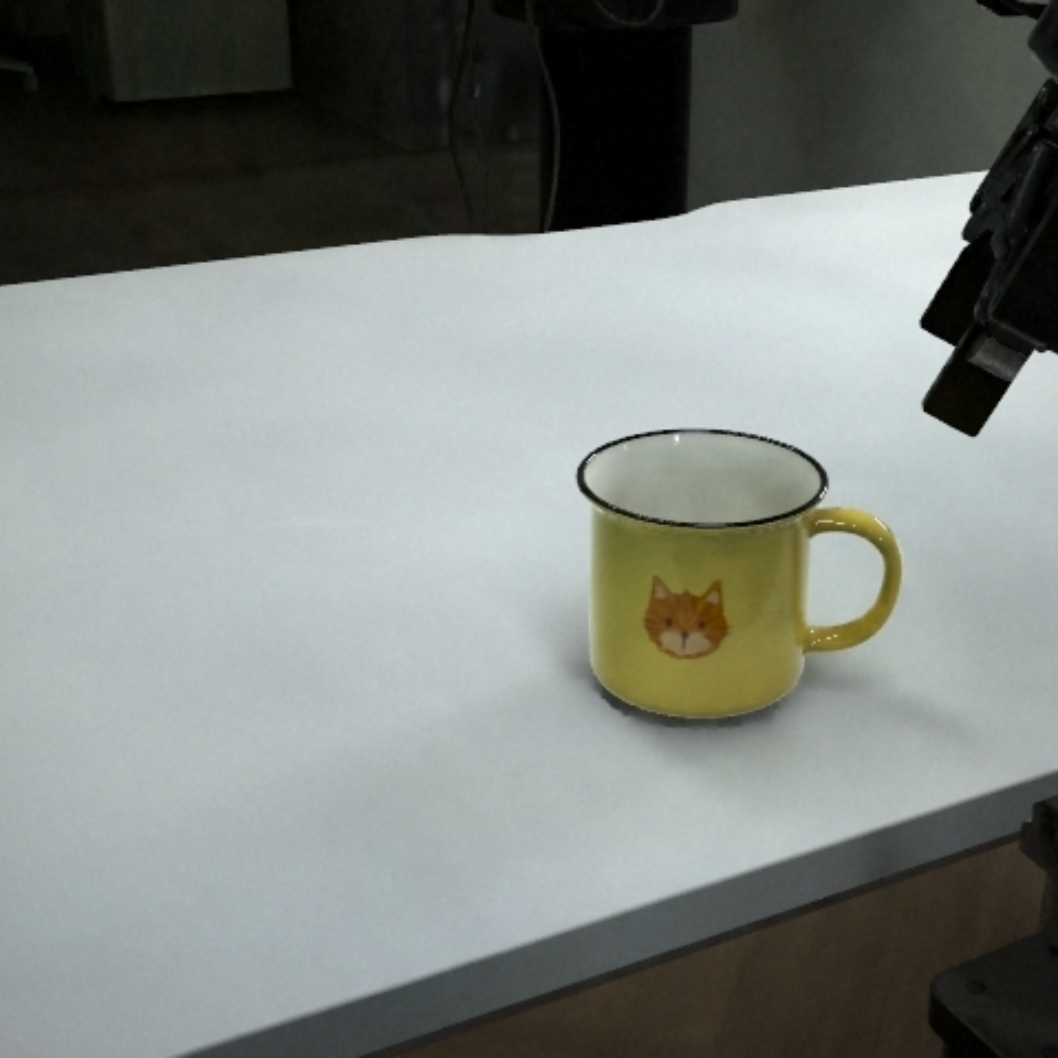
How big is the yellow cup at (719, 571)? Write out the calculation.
Real size ~ 12.0 cm
Edges: (588, 582), (903, 556)
Size in pixels = sqrt((903 - 588)**2 + (582 - 556)**2) = 316 px
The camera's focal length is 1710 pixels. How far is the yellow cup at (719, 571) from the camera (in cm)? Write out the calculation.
Distance from the camera = focal length * real size / size in pixels = 1710 * 12.0 / 316 = 64.9 cm
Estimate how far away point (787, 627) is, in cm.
65.0
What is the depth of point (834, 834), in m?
0.590
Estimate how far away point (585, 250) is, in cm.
127.2
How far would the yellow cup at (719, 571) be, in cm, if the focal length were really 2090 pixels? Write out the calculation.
Distance from the camera = focal length * real size / size in pixels = 2090 * 12.0 / 316 = 79.4 cm
